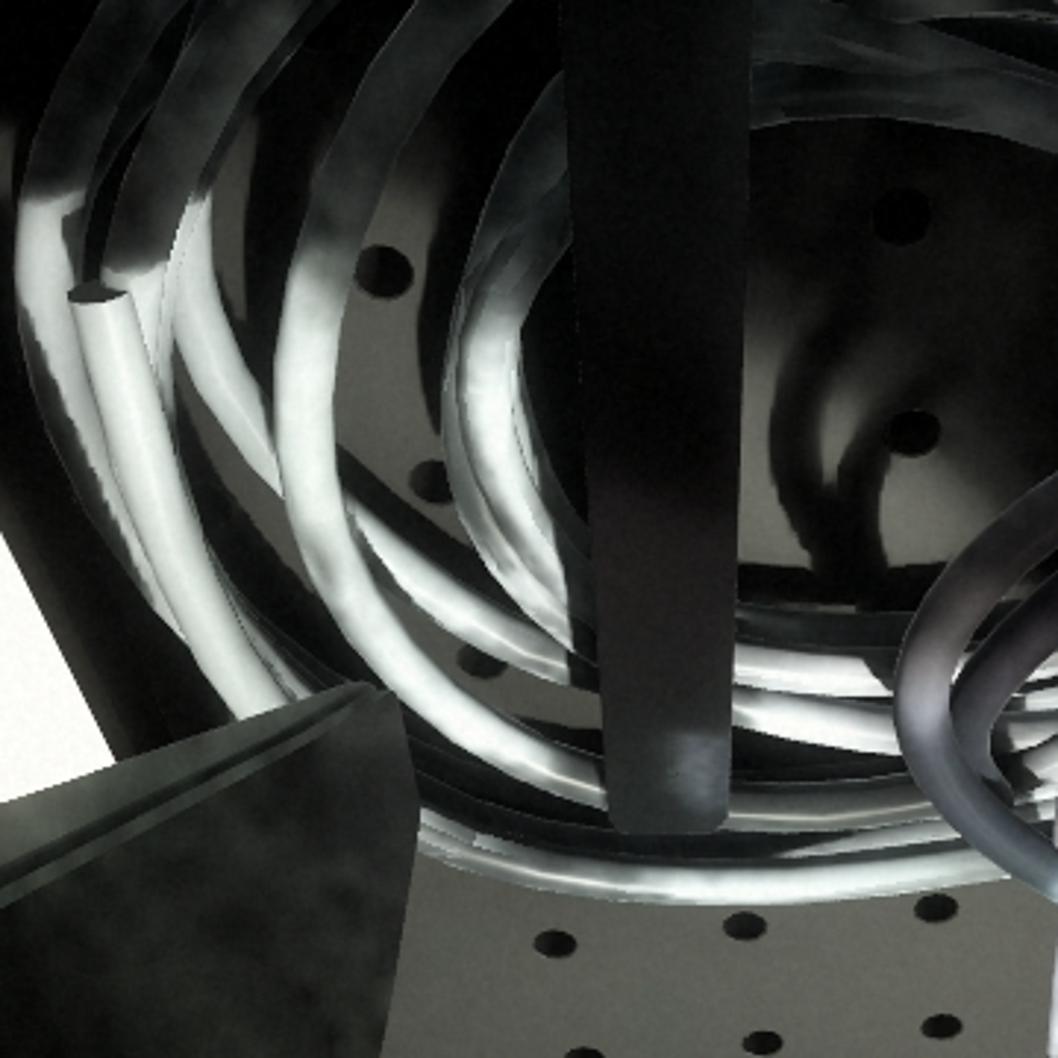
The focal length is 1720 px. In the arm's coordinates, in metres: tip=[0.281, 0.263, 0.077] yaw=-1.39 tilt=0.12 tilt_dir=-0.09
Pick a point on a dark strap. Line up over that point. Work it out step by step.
Dark strap: pixel (648, 283)
Going straight down, the gripper lands at: (719, 359)
Offset right in the picture ≈ -0.006 m
Offset up in the picture ≈ 0.007 m
Picture right, in the arm's axes = (cos(yaw), sin(yaw)) = (cos(-1.39), sin(-1.39)) = (0.180, -0.984)
Picture up, in the arm's axes = (-sin(yaw), cos(yaw)) = (0.984, 0.180)
Move = offset right · picture right + offset up · picture up = -0.006 · (0.180, -0.984) + 0.007 · (0.984, 0.180) = (0.006, 0.007) m
Goal = tip + move = (0.281, 0.263) + (0.006, 0.007) = (0.287, 0.270) m
Length of the move = √(0.006² + 0.007²) = 0.009 m
Lined up to begin with (within 0.02 m)? 0.009 < 0.02, so yes
